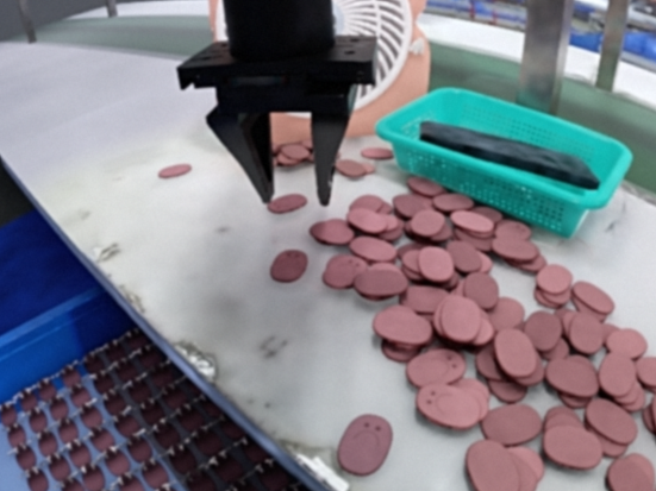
<question>Let me know the depth of the point at [556, 339]. Measure in mm. Answer in a sentence.</question>
<answer>The z-distance from the camera to the point at [556, 339] is 249 mm.</answer>
<question>The point at [543, 263] or the point at [651, 128]: which one is nearer the camera? Answer in a sentence.</question>
<answer>Between the point at [543, 263] and the point at [651, 128], the one closer to the camera is the point at [543, 263].</answer>
<question>The point at [289, 26] vs the point at [47, 386], which is nearer the lens? Answer in a sentence.</question>
<answer>Of the point at [289, 26] and the point at [47, 386], the shallower in depth is the point at [289, 26].</answer>
<question>The point at [425, 54] and the point at [114, 464]: which one is nearer to the camera? Answer in a sentence.</question>
<answer>Between the point at [114, 464] and the point at [425, 54], the nearer to the camera turns out to be the point at [114, 464].</answer>
<question>Next, the distance between the point at [651, 128] and the point at [47, 386]. Measure in mm. Answer in a sentence.</question>
<answer>The vector from the point at [651, 128] to the point at [47, 386] has a length of 916 mm.</answer>
<question>distance the point at [543, 263] and the point at [114, 464]
Measure in mm. Answer in a sentence.</question>
<answer>The actual distance between the point at [543, 263] and the point at [114, 464] is close to 441 mm.</answer>
